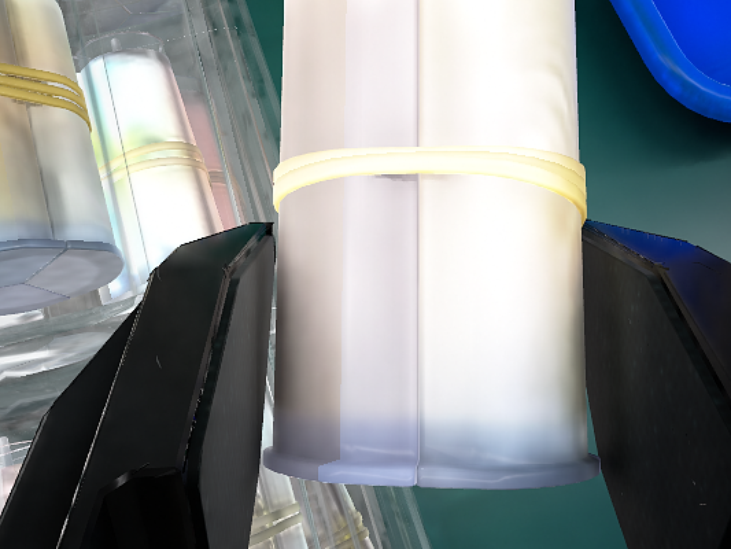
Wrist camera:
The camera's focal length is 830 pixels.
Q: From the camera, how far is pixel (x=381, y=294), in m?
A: about 0.085 m
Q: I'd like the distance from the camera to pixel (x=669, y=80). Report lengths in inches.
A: about 10.3 in
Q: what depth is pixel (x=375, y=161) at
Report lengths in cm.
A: about 8.5 cm
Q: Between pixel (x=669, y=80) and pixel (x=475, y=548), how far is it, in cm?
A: about 15.5 cm
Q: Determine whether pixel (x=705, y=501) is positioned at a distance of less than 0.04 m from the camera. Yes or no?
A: no
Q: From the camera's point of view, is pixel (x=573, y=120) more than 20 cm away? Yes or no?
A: no
